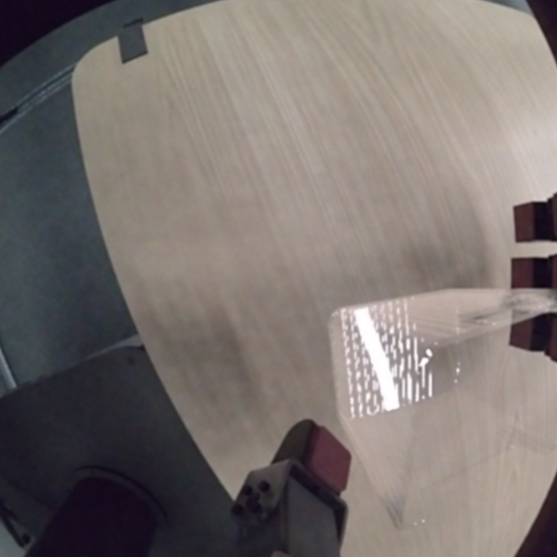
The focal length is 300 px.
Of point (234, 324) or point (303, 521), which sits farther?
point (234, 324)

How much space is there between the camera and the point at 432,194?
194 millimetres

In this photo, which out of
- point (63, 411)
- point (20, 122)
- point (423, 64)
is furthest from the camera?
point (20, 122)

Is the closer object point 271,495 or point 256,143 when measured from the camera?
point 271,495

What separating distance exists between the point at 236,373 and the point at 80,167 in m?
0.90

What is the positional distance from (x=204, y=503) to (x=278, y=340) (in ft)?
1.37

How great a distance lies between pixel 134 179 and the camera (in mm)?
174

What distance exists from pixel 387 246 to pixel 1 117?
4.184 ft

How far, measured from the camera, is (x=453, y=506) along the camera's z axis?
0.21m

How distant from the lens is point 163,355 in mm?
179

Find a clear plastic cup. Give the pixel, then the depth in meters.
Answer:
(450, 412), 0.167 meters

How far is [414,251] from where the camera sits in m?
0.19

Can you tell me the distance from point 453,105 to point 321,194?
0.489 feet

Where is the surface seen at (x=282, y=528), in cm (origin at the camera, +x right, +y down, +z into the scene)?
(0.0, 6.6, 6.2)

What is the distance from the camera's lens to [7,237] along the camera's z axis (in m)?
0.72

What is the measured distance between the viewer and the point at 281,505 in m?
0.07

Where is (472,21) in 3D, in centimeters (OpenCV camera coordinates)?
(20.8, -28.6, 19.9)

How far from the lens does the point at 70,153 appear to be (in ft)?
2.43
